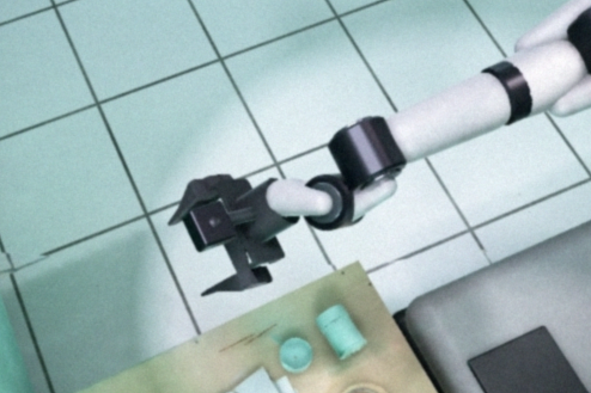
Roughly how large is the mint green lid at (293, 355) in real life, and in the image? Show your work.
True size ~ 4.9 cm
Edge pixels: (279, 355), (312, 355)
Size in the image = 312 - 279 = 33 px
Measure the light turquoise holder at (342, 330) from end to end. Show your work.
True size ~ 7.7 cm
Edge pixels: (326, 310), (354, 352)
Size in the image = sqrt((354 - 326)**2 + (352 - 310)**2) = 50 px
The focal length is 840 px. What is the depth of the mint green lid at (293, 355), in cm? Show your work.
Depth = focal length * true size / size in the image = 840 * 4.9 / 33 = 124.7 cm
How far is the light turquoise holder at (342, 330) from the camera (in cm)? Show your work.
Depth = focal length * true size / size in the image = 840 * 7.7 / 50 = 129.4 cm
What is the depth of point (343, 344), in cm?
123.2
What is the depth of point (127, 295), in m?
1.62
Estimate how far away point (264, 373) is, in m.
1.24
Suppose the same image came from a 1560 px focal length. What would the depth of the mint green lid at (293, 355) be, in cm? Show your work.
Depth = focal length * true size / size in the image = 1560 * 4.9 / 33 = 231.6 cm
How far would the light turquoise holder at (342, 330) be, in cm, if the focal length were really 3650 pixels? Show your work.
Depth = focal length * true size / size in the image = 3650 * 7.7 / 50 = 562.1 cm
